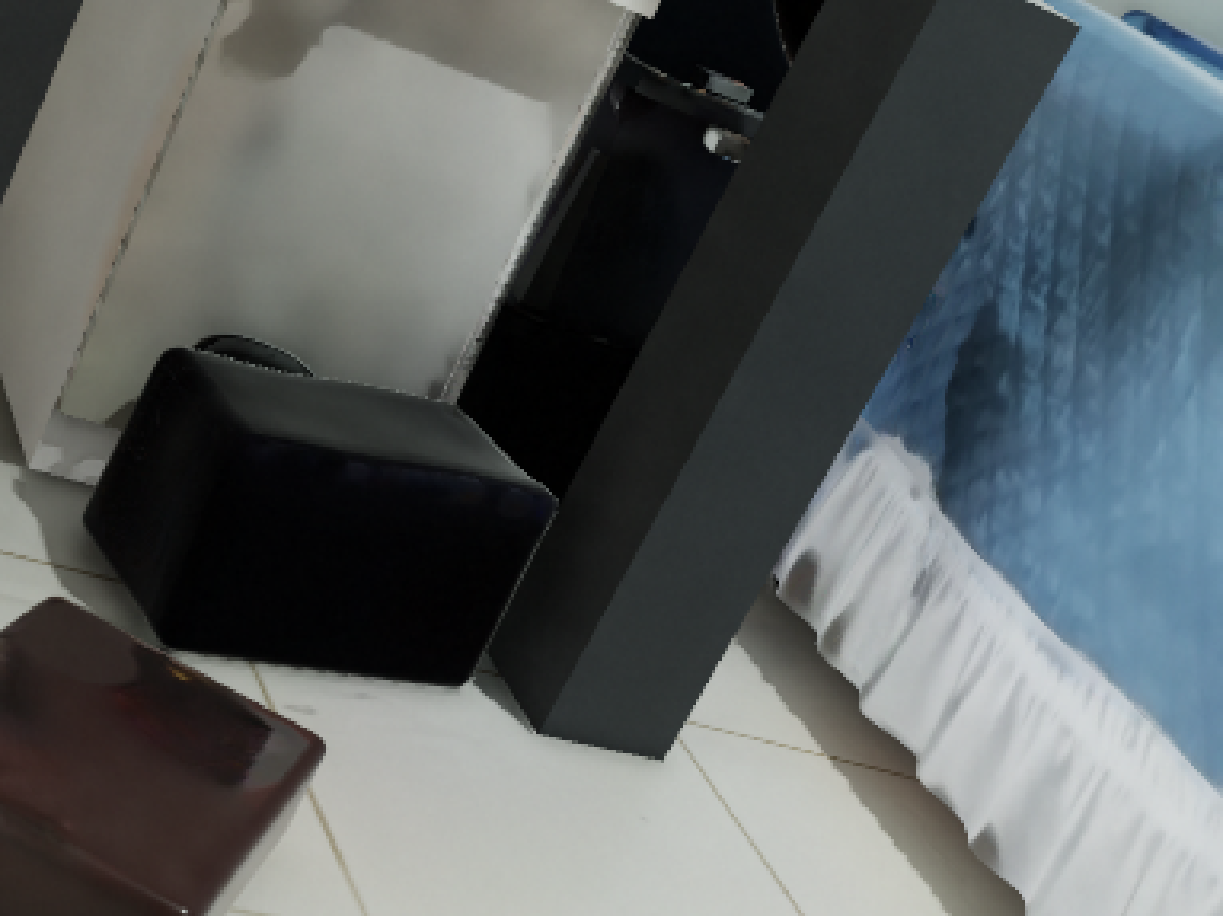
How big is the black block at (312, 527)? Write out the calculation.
True size ≈ 36.8 cm
Edge pixels: (108, 459), (514, 594)
Apparent size = √((514 − 108)² + (594 − 459)²) = 428 px
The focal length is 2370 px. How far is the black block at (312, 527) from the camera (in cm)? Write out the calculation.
Depth = focal length × true size / apparent size = 2370 × 36.8 / 428 = 203.8 cm
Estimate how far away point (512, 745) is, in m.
2.074
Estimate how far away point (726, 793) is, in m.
2.190
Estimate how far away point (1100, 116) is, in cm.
229.3
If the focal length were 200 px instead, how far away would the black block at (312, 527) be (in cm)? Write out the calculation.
Depth = focal length × true size / apparent size = 200 × 36.8 / 428 = 17.2 cm
